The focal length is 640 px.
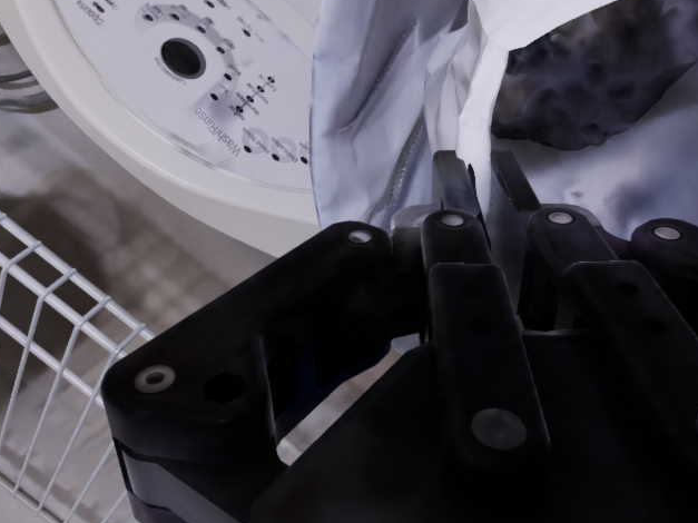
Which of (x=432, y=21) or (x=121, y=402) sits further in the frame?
(x=432, y=21)

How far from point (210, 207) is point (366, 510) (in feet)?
1.49

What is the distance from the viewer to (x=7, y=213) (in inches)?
28.58

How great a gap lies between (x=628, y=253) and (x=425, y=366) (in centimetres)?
5.5

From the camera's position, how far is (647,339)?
0.279 ft

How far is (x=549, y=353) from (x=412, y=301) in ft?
0.11

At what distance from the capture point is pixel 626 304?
92mm

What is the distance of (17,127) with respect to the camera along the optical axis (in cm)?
79.6

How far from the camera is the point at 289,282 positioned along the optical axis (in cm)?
10.7

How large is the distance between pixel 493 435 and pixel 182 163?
453mm

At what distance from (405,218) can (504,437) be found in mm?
71

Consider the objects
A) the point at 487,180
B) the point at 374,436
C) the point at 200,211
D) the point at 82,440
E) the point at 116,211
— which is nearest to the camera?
the point at 374,436

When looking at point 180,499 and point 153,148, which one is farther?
point 153,148

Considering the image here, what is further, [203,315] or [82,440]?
[82,440]

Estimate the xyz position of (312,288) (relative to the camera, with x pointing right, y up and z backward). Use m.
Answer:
(-0.006, -0.004, -0.106)

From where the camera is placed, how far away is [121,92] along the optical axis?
485 millimetres

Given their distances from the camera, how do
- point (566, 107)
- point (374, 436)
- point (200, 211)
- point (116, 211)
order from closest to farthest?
1. point (374, 436)
2. point (566, 107)
3. point (200, 211)
4. point (116, 211)

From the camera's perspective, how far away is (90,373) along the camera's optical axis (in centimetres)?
67.1

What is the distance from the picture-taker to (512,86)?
15.98 inches

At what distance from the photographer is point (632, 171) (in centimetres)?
35.4

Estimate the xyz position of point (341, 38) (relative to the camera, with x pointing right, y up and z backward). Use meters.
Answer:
(-0.003, 0.082, -0.230)

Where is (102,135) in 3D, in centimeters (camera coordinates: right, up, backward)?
(-18.6, 9.6, -48.2)
